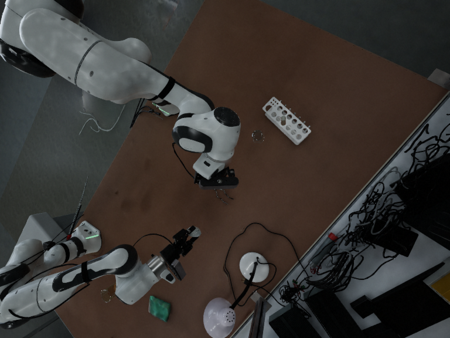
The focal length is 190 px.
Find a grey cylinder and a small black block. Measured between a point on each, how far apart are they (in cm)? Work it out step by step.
Grey cylinder: at (328, 240), depth ≈ 81.2 cm
Small black block: at (366, 305), depth ≈ 77.3 cm
Gap in the image plane ≈ 28.2 cm
Depth gap = 81.2 - 77.3 = 3.9 cm
Distance = √(gap in the image plane² + depth gap²) = √(28.2² + 3.9²) = 28.5 cm
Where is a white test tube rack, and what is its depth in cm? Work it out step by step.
Location: (296, 134)
Opposite edges: (268, 102), (305, 137)
Size in the image = √((305 - 268)² + (137 - 102)²) = 51 px
Real size ≈ 21.9 cm
Depth = focal length × real size / size in the image = 190 × 21.9 / 51 = 81.6 cm
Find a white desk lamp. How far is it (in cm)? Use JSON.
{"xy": [219, 318], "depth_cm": 64.1}
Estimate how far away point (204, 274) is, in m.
1.023
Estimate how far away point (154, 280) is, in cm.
72.4
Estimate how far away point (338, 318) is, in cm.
79.9
